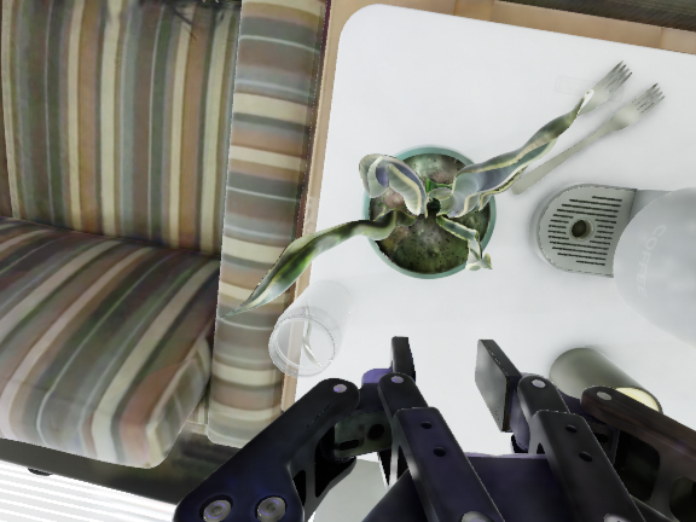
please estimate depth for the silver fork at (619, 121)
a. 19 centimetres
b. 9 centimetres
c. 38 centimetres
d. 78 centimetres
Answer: c
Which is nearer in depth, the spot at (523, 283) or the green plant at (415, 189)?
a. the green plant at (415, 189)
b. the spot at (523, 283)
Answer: a
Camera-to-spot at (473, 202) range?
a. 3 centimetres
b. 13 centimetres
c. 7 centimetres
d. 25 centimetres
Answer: d
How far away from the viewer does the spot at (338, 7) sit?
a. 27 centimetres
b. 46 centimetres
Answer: b
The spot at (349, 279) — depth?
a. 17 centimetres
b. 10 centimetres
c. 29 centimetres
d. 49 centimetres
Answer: d
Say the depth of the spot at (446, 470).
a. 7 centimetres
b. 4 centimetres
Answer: a
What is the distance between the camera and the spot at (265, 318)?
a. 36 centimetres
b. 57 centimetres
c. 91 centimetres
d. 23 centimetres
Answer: b
